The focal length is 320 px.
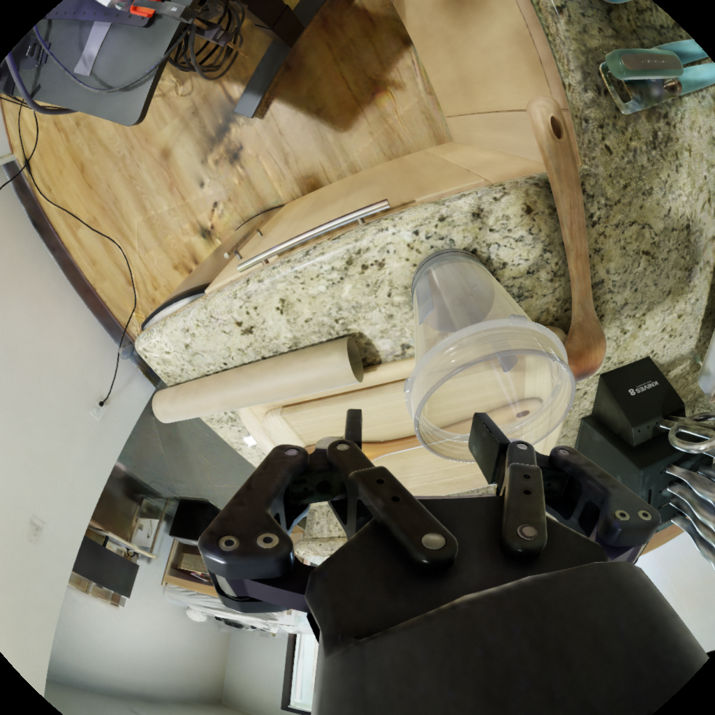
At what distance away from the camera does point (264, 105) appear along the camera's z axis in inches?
30.99

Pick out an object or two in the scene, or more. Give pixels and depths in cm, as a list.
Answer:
- cord (165,56): 20.7 cm
- tan tube (288,378): 31.4 cm
- clear cup (528,390): 20.2 cm
- kitchen scissors (708,429): 17.6 cm
- wooden spoon (547,130): 17.1 cm

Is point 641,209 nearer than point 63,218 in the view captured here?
Yes

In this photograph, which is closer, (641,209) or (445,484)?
(641,209)

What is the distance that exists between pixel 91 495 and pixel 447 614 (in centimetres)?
163.9

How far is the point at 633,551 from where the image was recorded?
6.1 centimetres

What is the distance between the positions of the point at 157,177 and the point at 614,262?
4.518 ft

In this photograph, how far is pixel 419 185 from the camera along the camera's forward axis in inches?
17.33

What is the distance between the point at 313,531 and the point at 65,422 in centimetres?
126.7

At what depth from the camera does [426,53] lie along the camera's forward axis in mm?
538

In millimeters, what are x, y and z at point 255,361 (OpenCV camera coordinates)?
(-119, 5, 362)

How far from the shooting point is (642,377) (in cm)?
31.1

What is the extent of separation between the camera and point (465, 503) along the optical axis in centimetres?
8.6

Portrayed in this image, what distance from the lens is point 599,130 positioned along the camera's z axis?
0.557 ft

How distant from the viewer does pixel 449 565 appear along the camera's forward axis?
6.0 cm

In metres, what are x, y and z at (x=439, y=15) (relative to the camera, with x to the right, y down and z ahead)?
(0.153, -0.637, 0.330)

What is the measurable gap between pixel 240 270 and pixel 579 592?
1.357 feet

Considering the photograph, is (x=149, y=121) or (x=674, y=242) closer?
(x=674, y=242)
